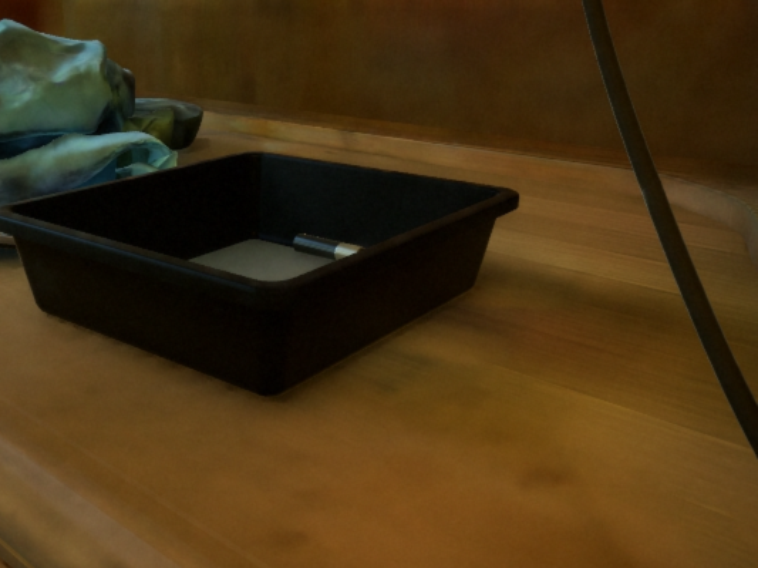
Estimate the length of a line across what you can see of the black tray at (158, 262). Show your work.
Real span ≈ 18.9 cm
Edge pixels: (12, 236), (451, 301)
Apparent span = √((451 − 12)² + (301 − 236)²) = 444 px
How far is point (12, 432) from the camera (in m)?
0.283
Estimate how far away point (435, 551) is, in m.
0.219
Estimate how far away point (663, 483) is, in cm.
24.8
